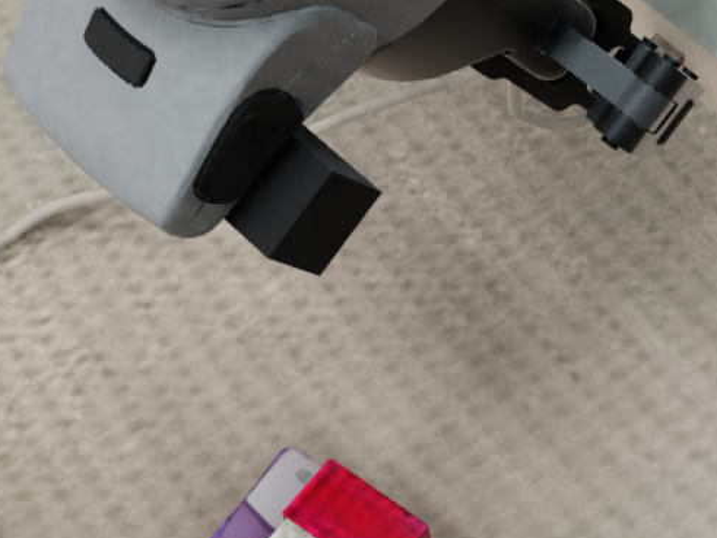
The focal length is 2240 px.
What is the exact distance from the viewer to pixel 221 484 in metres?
0.742

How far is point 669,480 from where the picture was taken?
2.386 ft

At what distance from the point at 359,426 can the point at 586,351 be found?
0.080 meters

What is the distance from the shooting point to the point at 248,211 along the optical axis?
51.7cm

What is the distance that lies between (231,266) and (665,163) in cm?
15.8

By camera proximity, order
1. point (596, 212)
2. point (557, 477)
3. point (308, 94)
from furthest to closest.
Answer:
1. point (596, 212)
2. point (557, 477)
3. point (308, 94)

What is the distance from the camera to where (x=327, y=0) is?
1.564 ft

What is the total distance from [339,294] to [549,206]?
0.265 ft

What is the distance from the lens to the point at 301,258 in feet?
1.718

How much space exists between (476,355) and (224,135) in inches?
11.08

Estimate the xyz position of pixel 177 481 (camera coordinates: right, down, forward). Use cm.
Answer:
(-5.9, 7.0, 74.4)

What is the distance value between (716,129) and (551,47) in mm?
253

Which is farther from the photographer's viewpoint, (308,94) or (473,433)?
(473,433)

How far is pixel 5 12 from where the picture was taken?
2.819ft

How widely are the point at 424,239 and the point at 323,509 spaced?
0.150 metres

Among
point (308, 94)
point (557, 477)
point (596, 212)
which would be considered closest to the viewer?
point (308, 94)

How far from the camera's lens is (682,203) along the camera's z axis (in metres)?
0.784

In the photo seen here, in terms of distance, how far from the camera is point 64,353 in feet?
2.542

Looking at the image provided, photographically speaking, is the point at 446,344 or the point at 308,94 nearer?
the point at 308,94

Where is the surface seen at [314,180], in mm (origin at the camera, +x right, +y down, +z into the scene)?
(-10, -20, 511)

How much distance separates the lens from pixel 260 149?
1.664 feet

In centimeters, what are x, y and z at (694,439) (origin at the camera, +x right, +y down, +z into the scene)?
(11.0, 5.6, 73.4)

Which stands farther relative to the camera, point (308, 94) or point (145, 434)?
point (145, 434)
